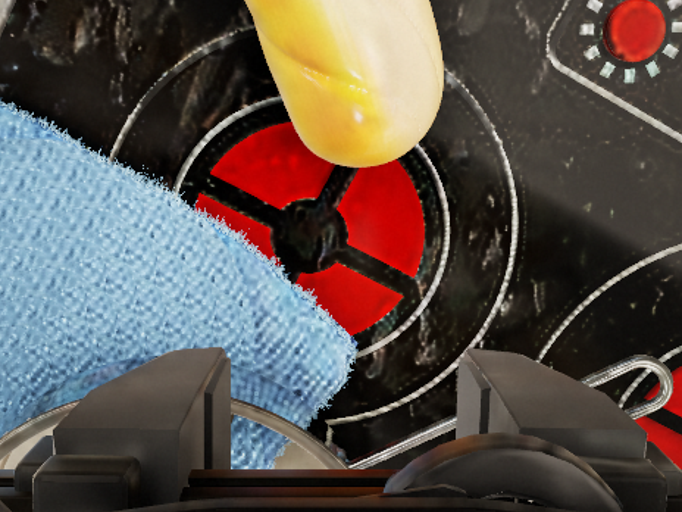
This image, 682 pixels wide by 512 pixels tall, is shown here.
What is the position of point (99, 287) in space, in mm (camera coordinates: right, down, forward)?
(-52, 7, 199)

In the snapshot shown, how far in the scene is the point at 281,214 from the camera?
0.660ft

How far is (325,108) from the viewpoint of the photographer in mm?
171

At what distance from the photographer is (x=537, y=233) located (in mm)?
206

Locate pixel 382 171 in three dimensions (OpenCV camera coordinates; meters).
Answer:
(0.009, -0.018, 0.200)

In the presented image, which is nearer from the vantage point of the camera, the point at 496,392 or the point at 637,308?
the point at 496,392

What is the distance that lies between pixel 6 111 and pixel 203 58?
0.133 feet

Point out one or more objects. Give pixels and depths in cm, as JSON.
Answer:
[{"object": "silver pot", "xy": [287, 406], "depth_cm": 19.4}]

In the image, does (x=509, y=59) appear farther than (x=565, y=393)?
Yes

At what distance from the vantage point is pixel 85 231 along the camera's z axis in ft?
0.639

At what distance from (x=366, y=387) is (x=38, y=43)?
0.337ft

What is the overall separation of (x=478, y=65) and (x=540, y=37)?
1.4 cm

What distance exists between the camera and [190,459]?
0.119 metres

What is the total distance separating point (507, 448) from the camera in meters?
0.099

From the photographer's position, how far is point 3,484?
118 mm

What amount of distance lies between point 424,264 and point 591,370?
4.8 centimetres

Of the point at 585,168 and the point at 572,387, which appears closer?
the point at 572,387

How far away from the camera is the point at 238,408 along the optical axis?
0.176 metres
